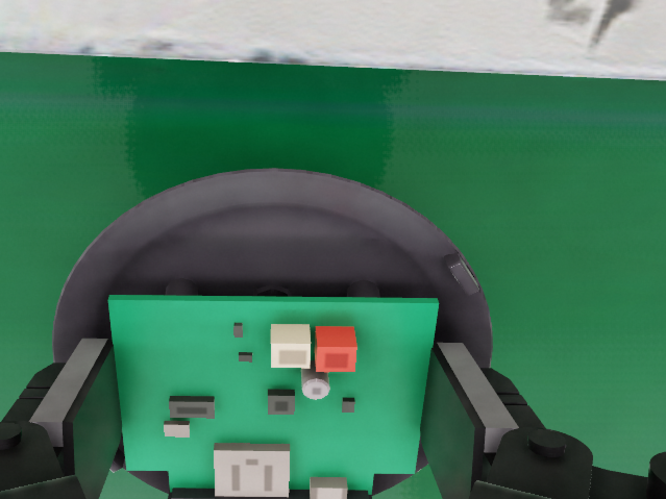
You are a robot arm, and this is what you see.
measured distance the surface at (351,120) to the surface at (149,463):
9.5cm
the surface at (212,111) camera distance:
18.7cm
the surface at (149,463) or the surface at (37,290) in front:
the surface at (149,463)
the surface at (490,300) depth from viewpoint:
22.6cm
